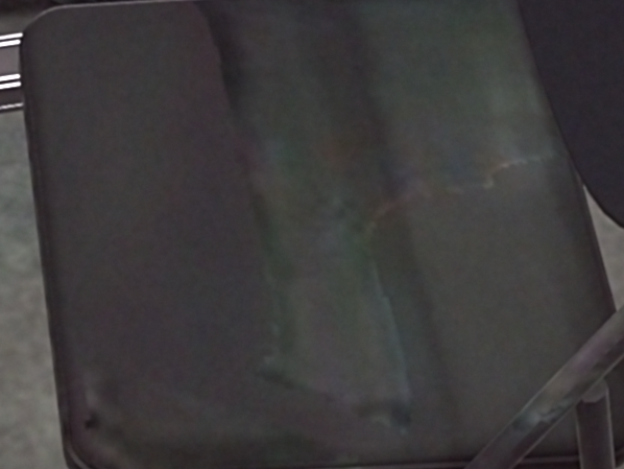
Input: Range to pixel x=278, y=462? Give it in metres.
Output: Its depth is about 1.6 m.
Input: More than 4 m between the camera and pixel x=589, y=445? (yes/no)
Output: no
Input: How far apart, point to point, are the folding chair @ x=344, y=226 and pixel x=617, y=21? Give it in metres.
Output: Looks like 0.3 m.
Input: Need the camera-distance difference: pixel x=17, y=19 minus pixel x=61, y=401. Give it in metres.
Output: Pixel x=17, y=19 is 0.7 m farther back.
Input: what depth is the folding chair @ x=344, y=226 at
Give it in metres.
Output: I'd estimate 1.7 m.
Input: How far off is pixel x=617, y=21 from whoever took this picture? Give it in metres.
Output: 1.5 m from the camera.
